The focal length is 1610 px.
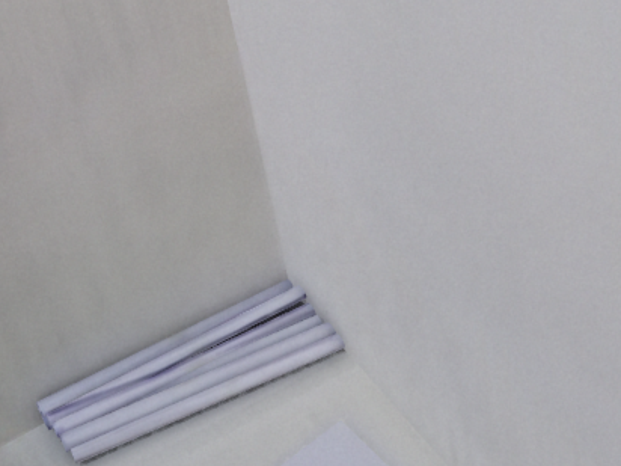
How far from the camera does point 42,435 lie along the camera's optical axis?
1.170 m

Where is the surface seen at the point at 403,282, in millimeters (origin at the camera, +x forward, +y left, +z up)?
(999, -58, -31)

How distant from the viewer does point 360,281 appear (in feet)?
3.516

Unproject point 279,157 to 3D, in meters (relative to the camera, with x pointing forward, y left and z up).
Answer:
(1.095, 0.021, 0.051)

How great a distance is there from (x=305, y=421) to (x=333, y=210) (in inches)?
7.02

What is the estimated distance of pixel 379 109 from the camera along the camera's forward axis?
89.2cm

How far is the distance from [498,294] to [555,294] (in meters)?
0.070

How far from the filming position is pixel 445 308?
955mm

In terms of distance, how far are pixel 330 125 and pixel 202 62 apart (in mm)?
121

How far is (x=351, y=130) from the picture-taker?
3.104 ft

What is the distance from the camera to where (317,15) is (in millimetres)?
904

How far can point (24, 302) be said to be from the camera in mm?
1094

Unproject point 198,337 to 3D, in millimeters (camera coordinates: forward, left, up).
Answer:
(1185, 82, -76)

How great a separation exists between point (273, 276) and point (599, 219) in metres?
0.519

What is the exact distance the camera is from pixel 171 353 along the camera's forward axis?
117.7 cm

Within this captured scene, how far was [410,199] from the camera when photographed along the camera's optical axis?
918 millimetres
